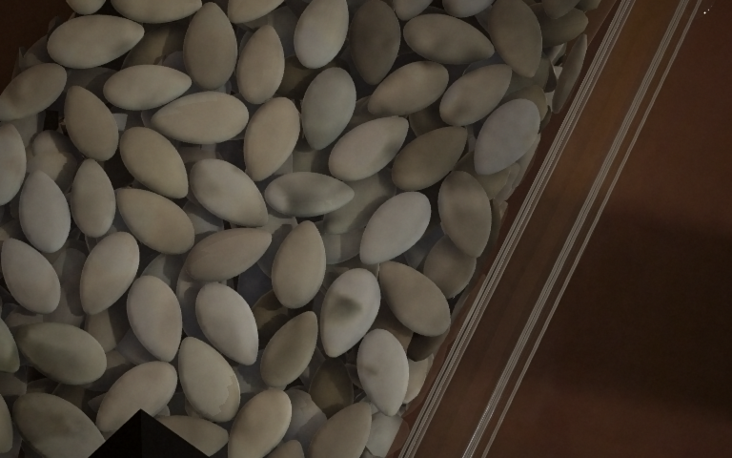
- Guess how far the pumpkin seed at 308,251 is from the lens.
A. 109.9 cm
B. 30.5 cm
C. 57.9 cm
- C
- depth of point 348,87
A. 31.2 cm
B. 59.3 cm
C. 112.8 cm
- B
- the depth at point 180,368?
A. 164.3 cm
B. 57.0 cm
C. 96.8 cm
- B
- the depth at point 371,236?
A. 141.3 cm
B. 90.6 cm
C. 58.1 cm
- C
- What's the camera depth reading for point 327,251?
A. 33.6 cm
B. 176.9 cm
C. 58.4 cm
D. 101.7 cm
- C
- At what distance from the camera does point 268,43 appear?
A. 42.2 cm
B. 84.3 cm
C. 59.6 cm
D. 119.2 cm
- C
